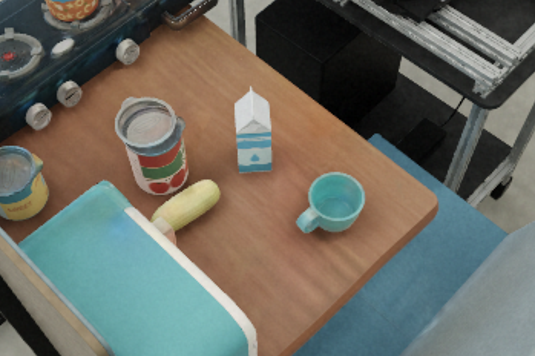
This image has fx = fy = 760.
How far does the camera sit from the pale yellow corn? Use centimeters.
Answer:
Around 81.8 centimetres
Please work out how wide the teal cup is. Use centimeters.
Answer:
Around 5.6 centimetres
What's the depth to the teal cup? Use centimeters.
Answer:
Around 84.0 centimetres
